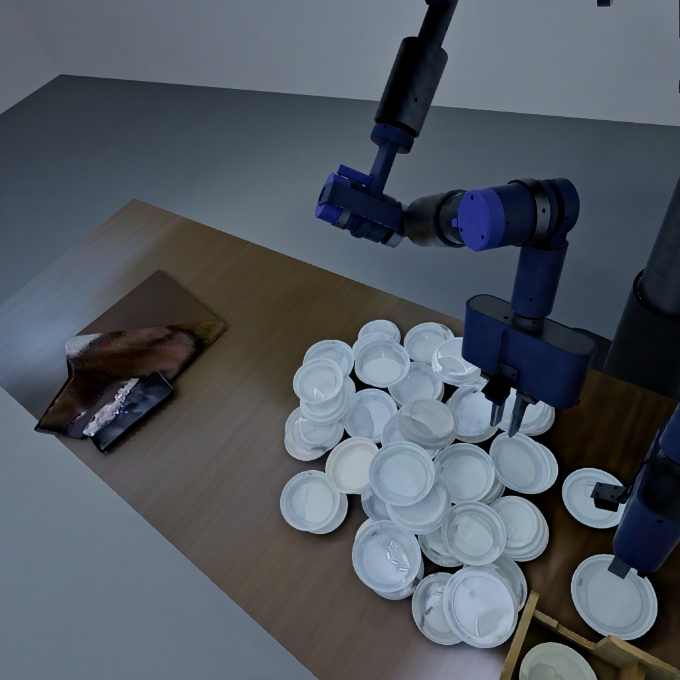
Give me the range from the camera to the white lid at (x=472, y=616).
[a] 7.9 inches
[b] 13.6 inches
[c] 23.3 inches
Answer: c
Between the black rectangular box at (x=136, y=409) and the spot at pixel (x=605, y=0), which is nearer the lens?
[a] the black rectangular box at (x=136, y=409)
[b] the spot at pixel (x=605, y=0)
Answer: b
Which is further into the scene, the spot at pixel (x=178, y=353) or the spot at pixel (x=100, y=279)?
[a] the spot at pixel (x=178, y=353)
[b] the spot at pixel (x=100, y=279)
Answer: b
